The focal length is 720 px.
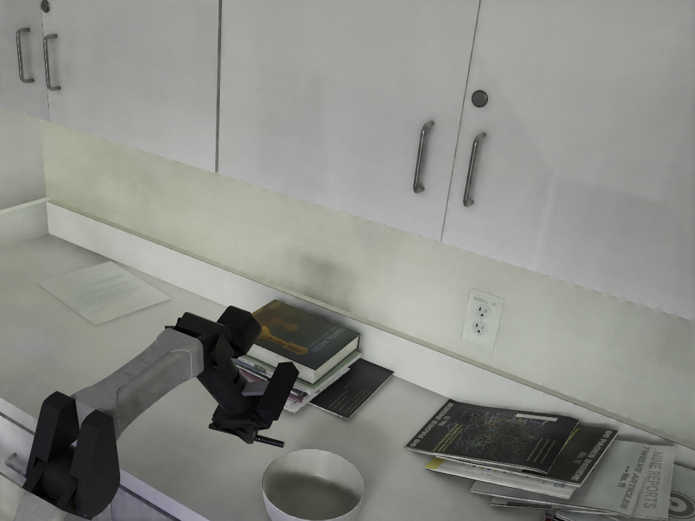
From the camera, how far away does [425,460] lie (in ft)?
4.516

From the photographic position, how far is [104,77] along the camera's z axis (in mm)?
1383

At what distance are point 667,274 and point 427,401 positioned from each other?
0.710m

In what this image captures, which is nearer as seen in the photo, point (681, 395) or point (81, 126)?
point (681, 395)

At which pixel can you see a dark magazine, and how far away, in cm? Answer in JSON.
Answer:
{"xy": [573, 454], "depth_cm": 129.6}

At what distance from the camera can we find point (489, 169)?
1040 mm

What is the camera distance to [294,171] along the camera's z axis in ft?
4.006

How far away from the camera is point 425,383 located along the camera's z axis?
1.594 meters

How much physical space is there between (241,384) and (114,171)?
3.467 feet

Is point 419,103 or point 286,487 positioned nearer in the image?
point 419,103

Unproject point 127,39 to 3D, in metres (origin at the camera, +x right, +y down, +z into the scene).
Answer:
(-0.401, -0.403, 1.321)

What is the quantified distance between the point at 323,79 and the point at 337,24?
0.087 meters

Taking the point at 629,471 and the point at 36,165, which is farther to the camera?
the point at 36,165

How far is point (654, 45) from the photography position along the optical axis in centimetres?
87.8

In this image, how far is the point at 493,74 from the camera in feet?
3.264

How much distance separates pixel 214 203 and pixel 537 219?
97.0 cm

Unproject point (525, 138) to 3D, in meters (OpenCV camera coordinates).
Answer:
(0.246, -0.169, 0.998)

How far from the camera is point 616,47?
901mm
